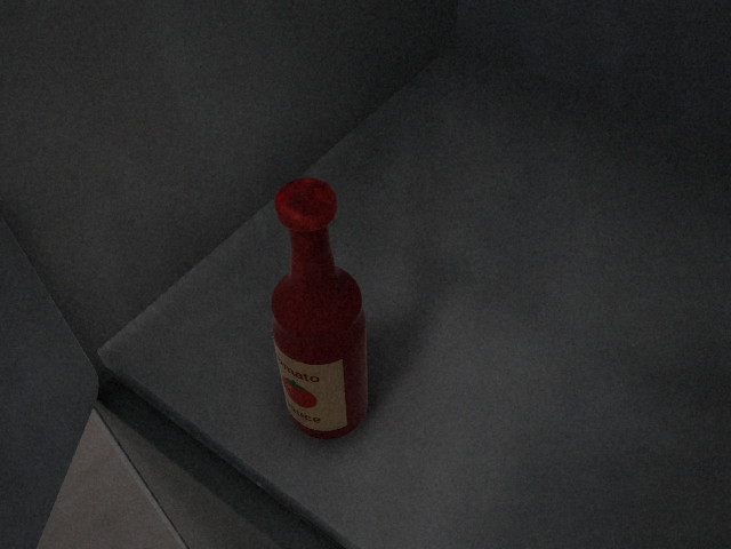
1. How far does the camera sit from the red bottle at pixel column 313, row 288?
The red bottle at pixel column 313, row 288 sits about 0.194 m away.
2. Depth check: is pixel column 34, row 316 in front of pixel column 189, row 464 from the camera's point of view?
Yep
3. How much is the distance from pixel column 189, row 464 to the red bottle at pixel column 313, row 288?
Somewhere around 0.106 m.
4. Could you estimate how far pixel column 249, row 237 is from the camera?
0.319 m or so.
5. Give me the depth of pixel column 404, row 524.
I'd estimate 0.231 m.
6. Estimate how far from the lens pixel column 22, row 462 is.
Looks like 0.216 m.
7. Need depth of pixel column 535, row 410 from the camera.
Roughly 0.258 m from the viewpoint.
